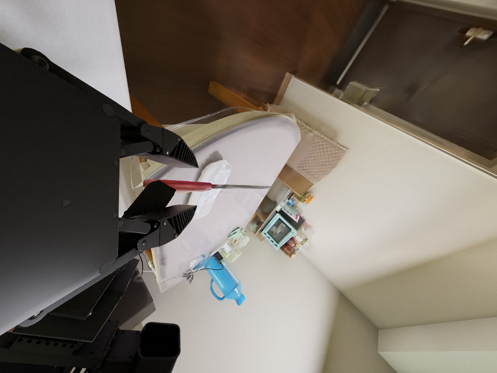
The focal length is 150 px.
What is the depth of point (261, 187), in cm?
23.6
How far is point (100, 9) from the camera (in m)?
0.186
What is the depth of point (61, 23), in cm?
17.4
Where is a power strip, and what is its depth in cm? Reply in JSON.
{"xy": [226, 247], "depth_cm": 104.1}
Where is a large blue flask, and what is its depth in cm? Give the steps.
Pixel: (224, 279)
Opposite edges: (212, 293), (238, 278)
Span in the image = sqrt((238 - 212)^2 + (293 - 278)^2) = 30 px
True span: about 20.0 cm
Distance = focal length * true span / span in the image = 150 * 20.0 / 30 = 100.0 cm
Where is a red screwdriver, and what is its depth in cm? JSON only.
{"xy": [204, 186], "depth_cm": 19.8}
